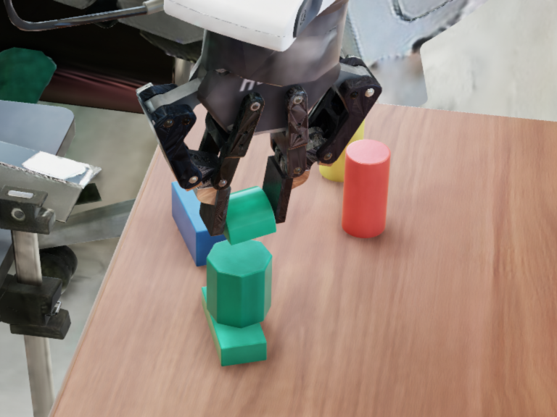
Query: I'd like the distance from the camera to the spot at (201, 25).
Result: About 74.3 centimetres.
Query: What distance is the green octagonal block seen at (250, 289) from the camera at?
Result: About 94.3 centimetres.
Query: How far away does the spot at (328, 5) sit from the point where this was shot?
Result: About 77.4 centimetres.
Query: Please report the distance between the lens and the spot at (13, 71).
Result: About 247.0 centimetres.
